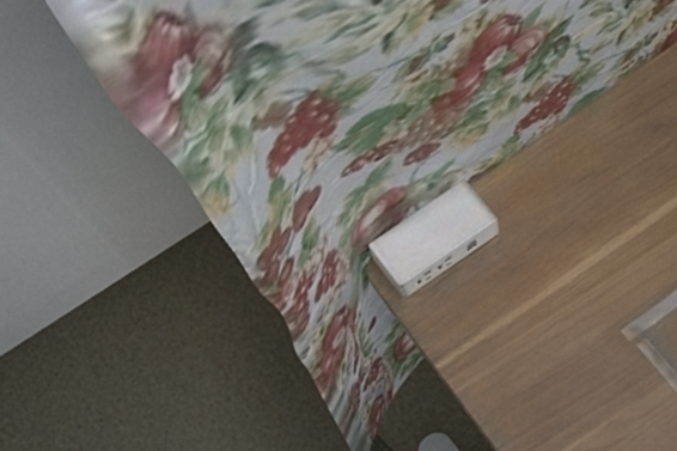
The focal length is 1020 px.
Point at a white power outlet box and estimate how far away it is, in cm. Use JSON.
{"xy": [434, 227], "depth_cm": 123.3}
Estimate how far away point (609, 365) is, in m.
1.202
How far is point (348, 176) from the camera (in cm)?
107.7
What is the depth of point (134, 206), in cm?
210.2
